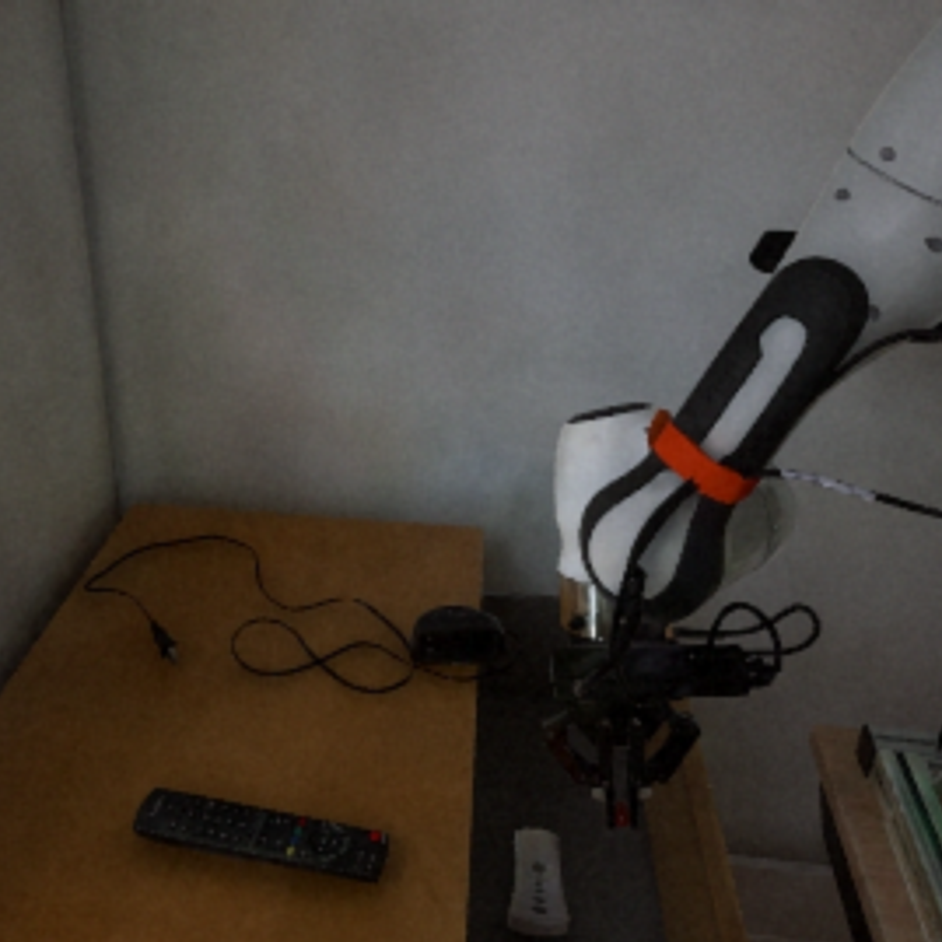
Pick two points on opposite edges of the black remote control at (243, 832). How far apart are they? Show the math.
Actual size ≈ 21.3 cm
Edge pixels: (136, 811), (386, 861)
Apparent size = √((386 - 136)² + (861 - 811)²) = 255 px
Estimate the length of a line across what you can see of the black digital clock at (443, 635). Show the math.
Actual size ≈ 10.0 cm
Edge pixels: (409, 635), (504, 635)
Apparent size = 504 - 409 = 95 px
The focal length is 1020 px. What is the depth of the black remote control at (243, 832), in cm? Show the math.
Distance = focal length · actual size / apparent size = 1020 · 21.3 / 255 = 85.2 cm
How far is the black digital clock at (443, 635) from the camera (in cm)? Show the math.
Distance = focal length · actual size / apparent size = 1020 · 10.0 / 95 = 107.4 cm
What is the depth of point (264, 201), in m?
1.26
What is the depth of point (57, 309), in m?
1.22
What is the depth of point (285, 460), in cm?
141.8
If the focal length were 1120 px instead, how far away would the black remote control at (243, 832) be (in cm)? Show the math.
Distance = focal length · actual size / apparent size = 1120 · 21.3 / 255 = 93.6 cm
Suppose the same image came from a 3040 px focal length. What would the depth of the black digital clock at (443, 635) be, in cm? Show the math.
Distance = focal length · actual size / apparent size = 3040 · 10.0 / 95 = 320.0 cm
